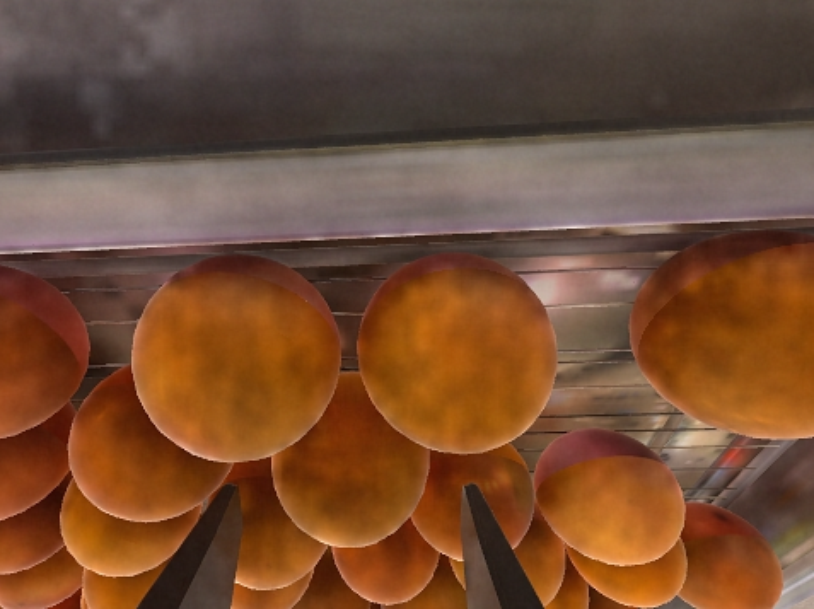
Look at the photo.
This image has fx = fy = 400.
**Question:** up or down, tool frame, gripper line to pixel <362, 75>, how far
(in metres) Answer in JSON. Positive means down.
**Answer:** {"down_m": -0.087}

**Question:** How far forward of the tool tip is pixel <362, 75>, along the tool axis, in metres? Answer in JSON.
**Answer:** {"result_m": 0.023}

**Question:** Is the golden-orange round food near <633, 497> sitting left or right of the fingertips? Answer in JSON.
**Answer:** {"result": "right"}

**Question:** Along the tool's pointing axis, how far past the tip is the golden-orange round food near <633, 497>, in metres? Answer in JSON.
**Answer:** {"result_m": 0.014}

